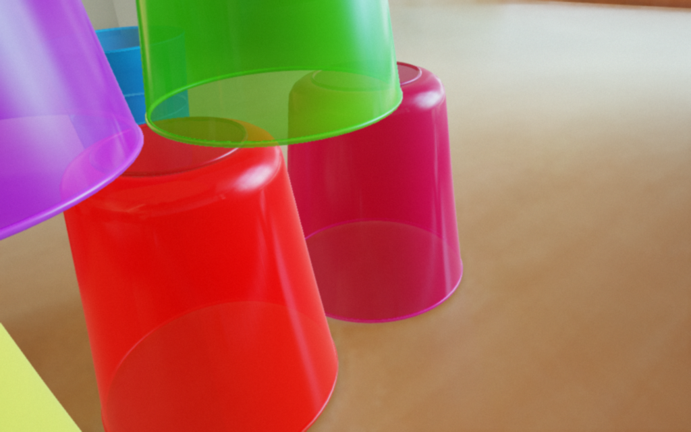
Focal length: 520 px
Q1. Camera distance of the surface at (512, 44)? [millimeters] Don't use digits.
A1. Six hundred six millimetres.

Q2. What's the camera's distance to the surface at (584, 383)? [millimeters] Don't use digits.
A2. One hundred sixty-six millimetres.

Q3. From where the camera sits, does the surface at (599, 36) lie nearer than the surface at (566, 243)? Yes or no?
A3. No.

